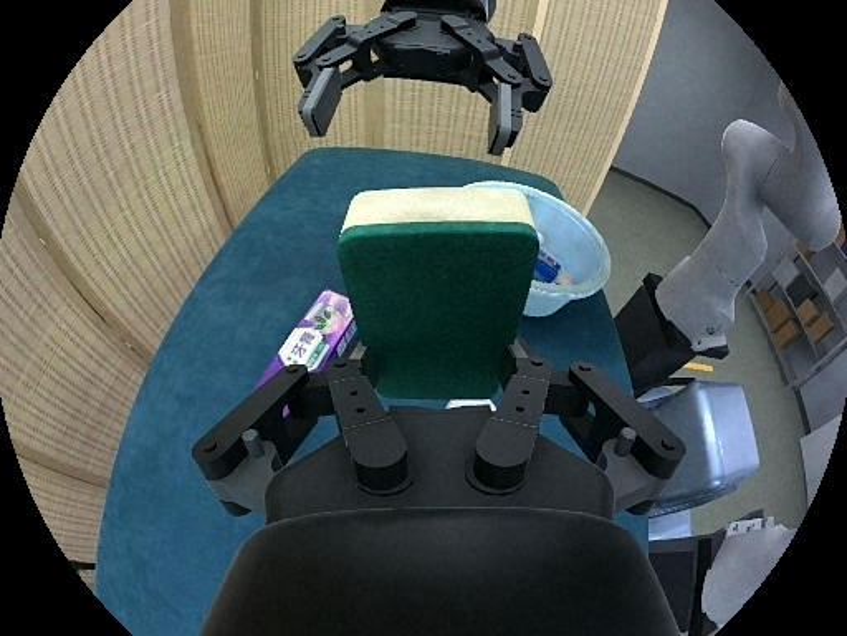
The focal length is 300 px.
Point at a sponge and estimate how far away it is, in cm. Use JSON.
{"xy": [407, 269], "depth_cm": 9.6}
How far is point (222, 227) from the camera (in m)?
0.745
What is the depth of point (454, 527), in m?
0.023
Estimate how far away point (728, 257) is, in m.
0.279
